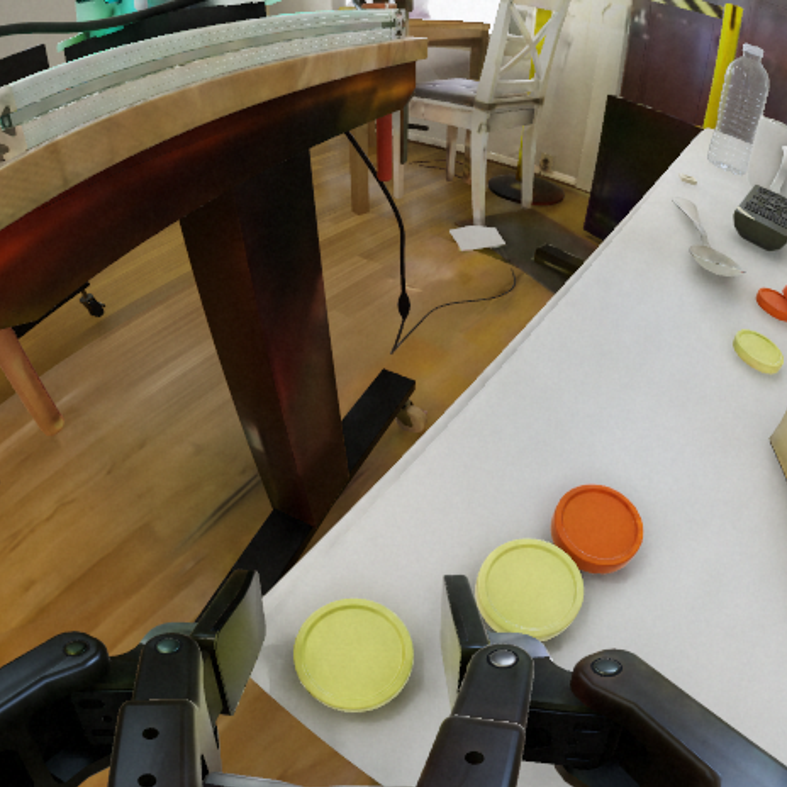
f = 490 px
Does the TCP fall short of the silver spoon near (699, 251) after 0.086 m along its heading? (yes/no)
Yes.
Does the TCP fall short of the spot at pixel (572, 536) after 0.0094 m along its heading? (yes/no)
Yes.
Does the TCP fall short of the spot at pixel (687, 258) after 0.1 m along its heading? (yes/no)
Yes.
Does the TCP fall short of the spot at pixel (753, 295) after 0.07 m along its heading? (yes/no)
Yes.
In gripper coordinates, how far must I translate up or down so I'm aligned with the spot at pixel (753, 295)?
Go 0.114 m up.
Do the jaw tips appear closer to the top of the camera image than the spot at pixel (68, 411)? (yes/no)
No.
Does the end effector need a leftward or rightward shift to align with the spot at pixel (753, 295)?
My answer: right.
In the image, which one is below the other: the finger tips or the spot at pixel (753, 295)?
In the image, the finger tips are below the spot at pixel (753, 295).
